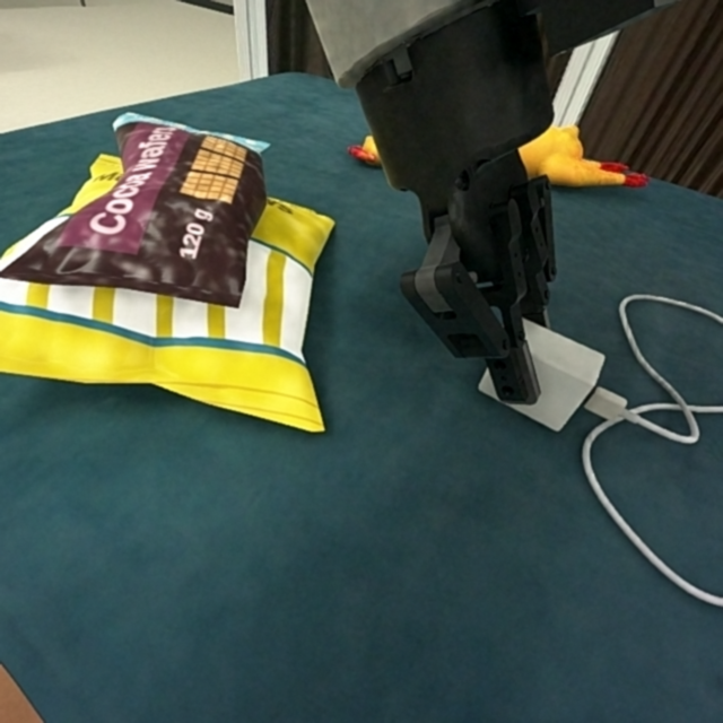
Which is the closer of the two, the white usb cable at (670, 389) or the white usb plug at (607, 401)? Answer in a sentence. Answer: Looking at the white usb cable at (670, 389) and the white usb plug at (607, 401), what sits nearer the lens is the white usb plug.
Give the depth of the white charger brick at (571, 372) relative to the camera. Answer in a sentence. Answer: The range from the camera to the white charger brick at (571, 372) is 21.1 cm.
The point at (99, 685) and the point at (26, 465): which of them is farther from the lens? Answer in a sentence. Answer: Comparing the point at (99, 685) with the point at (26, 465), the object at greater depth is the point at (26, 465).
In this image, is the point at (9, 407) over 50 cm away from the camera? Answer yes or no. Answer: no
